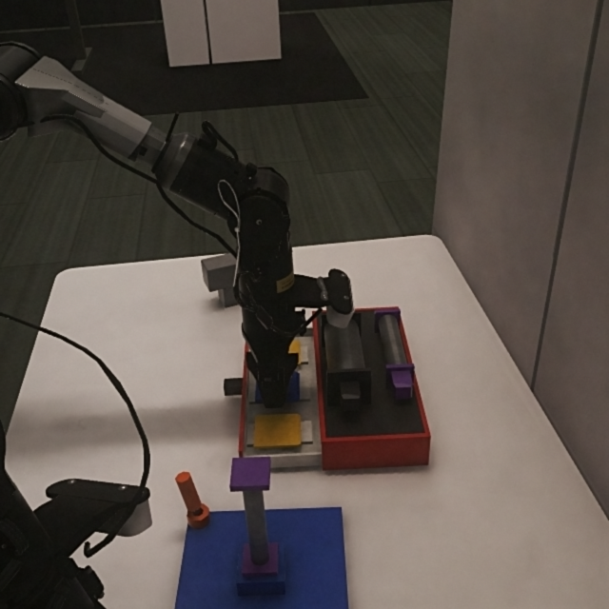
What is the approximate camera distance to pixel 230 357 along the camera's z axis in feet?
2.982

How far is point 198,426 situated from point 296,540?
202 millimetres

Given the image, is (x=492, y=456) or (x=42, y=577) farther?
(x=492, y=456)

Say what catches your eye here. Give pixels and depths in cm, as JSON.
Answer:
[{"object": "yellow blue square tile", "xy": [273, 434], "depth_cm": 76.9}, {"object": "grey purple-ended rod", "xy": [396, 363], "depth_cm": 77.7}, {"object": "long purple-ended rod", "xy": [254, 480], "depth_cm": 54.9}, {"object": "pin", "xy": [182, 478], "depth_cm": 65.1}, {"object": "dark grey column", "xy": [349, 359], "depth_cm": 75.9}]

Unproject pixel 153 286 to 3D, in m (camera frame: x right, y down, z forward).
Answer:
(-0.221, -0.026, 1.057)

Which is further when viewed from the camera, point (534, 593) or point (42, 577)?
point (534, 593)

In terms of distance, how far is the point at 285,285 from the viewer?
0.725m

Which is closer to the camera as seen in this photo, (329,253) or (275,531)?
(275,531)

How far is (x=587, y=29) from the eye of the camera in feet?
2.035

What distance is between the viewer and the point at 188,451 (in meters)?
0.774

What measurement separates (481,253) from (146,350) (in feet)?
1.506

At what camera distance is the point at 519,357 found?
2.836ft

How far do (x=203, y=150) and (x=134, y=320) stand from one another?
1.293ft

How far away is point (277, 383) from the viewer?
784 millimetres

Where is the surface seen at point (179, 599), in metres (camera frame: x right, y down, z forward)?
(-0.106, 0.250, 0.612)

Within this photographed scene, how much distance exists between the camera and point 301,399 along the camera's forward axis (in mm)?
820

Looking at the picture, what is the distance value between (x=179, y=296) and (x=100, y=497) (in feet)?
1.972

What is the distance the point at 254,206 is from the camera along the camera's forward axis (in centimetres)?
66.3
